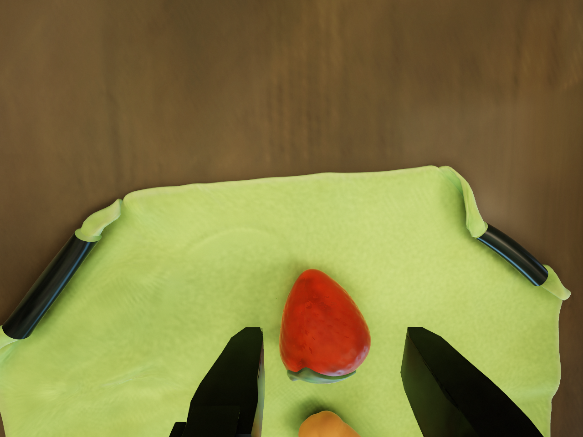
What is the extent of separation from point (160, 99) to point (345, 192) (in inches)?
3.62

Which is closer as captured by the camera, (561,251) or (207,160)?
(207,160)

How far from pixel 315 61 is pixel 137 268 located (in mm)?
122

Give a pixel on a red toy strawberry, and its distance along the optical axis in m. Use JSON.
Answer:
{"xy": [317, 342], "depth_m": 0.108}

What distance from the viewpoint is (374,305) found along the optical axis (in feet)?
0.488

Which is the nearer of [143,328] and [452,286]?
[143,328]

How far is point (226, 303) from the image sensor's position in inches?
5.34

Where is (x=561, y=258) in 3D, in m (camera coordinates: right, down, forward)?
(0.159, 0.024, 0.168)

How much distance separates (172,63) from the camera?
0.393 ft

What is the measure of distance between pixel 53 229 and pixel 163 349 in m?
0.072

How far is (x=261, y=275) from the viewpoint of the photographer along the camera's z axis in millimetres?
137

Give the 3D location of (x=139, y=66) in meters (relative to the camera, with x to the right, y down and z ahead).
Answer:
(-0.063, -0.063, 0.118)

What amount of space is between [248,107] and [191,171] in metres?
0.039

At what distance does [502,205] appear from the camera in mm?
156

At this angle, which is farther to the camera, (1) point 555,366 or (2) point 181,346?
(1) point 555,366

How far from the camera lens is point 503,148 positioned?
151 mm

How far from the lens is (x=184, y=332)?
0.134 m

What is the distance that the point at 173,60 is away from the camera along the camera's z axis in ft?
0.393
